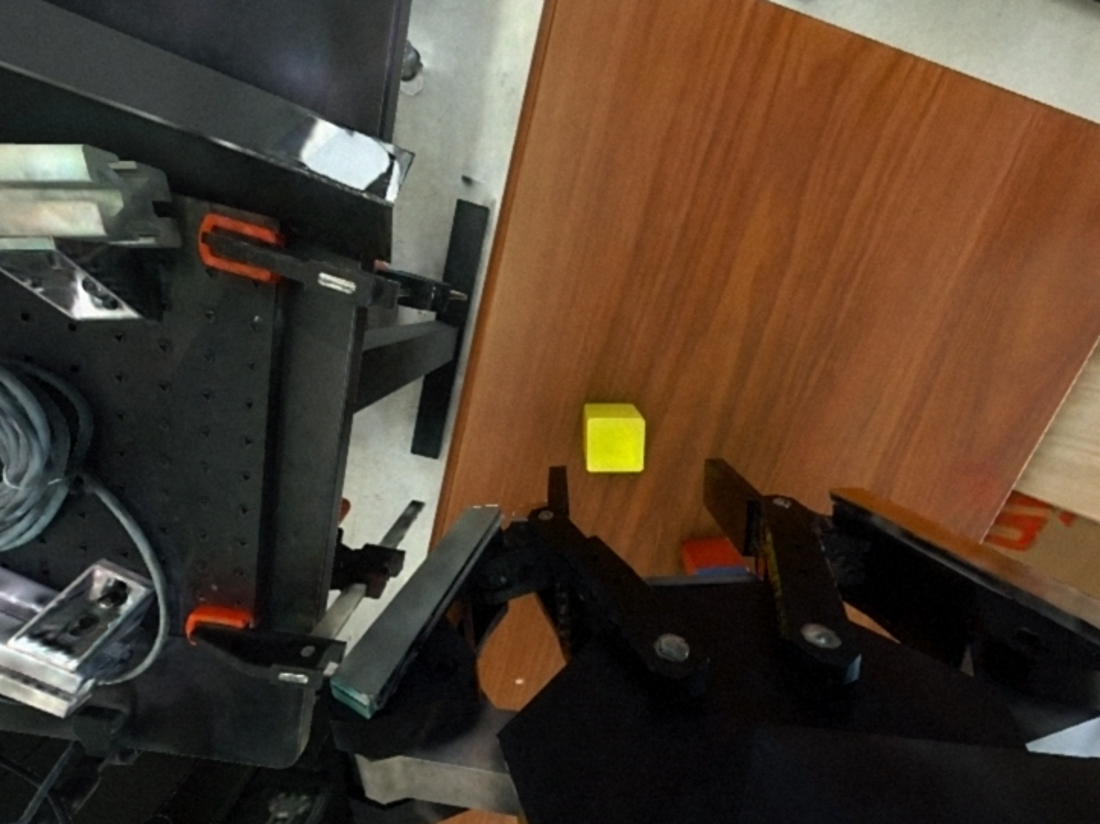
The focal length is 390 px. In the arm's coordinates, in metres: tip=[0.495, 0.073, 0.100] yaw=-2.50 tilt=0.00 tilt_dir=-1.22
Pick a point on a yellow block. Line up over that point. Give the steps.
Yellow block: pixel (615, 432)
Where the gripper would land: (621, 454)
Gap right in the image ≈ -0.003 m
Gap up in the image ≈ 0.011 m
Image right, in the arm's axes = (cos(yaw), sin(yaw)) = (cos(-2.50), sin(-2.50)) = (-0.801, -0.598)
Image up, in the arm's axes = (-sin(yaw), cos(yaw)) = (0.598, -0.801)
Move = gap right × image right + gap up × image up = -0.003 × (-0.801, -0.598) + 0.011 × (0.598, -0.801) = (0.009, -0.007) m
Target = tip + move = (0.495, 0.073) + (0.009, -0.007) = (0.504, 0.066) m
Length of the move = √(0.009² + (-0.007)²) = 0.011 m
Lined up before moving (within 0.02 m)? 0.011 < 0.02, so yes
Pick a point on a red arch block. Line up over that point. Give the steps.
Red arch block: pixel (697, 554)
Where the gripper would land: (621, 454)
Gap right in the image ≈ 0.046 m
Gap up in the image ≈ -0.072 m
Image right, in the arm's axes = (cos(yaw), sin(yaw)) = (cos(-2.50), sin(-2.50)) = (-0.801, -0.598)
Image up, in the arm's axes = (-sin(yaw), cos(yaw)) = (0.598, -0.801)
Move = gap right × image right + gap up × image up = 0.046 × (-0.801, -0.598) + (-0.072) × (0.598, -0.801) = (-0.080, 0.030) m
Target = tip + move = (0.495, 0.073) + (-0.080, 0.030) = (0.415, 0.103) m
Length of the move = √((-0.080)² + 0.030²) = 0.085 m
Lined up before moving (within 0.02 m)? 0.085 ≥ 0.02, so no
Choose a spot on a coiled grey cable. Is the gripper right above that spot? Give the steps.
Coiled grey cable: pixel (37, 453)
Where the gripper would land: (621, 454)
Gap right in the image ≈ -0.325 m
Gap up in the image ≈ 0.004 m
Image right, in the arm's axes = (cos(yaw), sin(yaw)) = (cos(-2.50), sin(-2.50)) = (-0.801, -0.598)
Image up, in the arm's axes = (-sin(yaw), cos(yaw)) = (0.598, -0.801)
Move = gap right × image right + gap up × image up = -0.325 × (-0.801, -0.598) + 0.004 × (0.598, -0.801) = (0.263, 0.191) m
Target = tip + move = (0.495, 0.073) + (0.263, 0.191) = (0.758, 0.264) m
Length of the move = √(0.263² + 0.191²) = 0.325 m
Lined up (within 0.02 m)? 0.325 ≥ 0.02, so no
